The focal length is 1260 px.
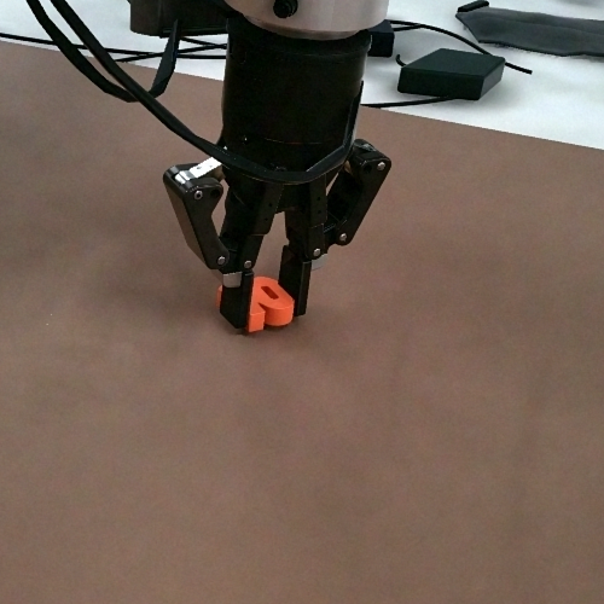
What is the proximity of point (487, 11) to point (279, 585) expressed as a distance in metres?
0.90

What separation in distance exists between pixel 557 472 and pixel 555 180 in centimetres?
37.8

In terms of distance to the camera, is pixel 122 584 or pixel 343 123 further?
pixel 343 123

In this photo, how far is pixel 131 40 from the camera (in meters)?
1.17

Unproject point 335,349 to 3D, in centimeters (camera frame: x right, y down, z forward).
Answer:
(2.0, 2.8, 74.6)

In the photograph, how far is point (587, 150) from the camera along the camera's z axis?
1.05m

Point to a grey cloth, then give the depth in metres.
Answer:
[523,34], 1.292 metres

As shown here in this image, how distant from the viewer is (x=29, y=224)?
832 millimetres

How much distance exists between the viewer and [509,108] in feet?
3.73

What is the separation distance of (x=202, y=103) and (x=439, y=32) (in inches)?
13.99

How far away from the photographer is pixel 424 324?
0.78 meters

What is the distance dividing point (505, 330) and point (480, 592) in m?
0.24

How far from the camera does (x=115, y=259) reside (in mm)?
806

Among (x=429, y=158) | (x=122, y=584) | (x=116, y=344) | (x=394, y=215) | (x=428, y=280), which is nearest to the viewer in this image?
(x=122, y=584)

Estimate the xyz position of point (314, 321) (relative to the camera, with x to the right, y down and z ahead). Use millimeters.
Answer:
(8, 12, 770)

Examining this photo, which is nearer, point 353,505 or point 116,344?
point 353,505

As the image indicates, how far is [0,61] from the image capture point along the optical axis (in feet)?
3.50

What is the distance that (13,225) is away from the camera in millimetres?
828
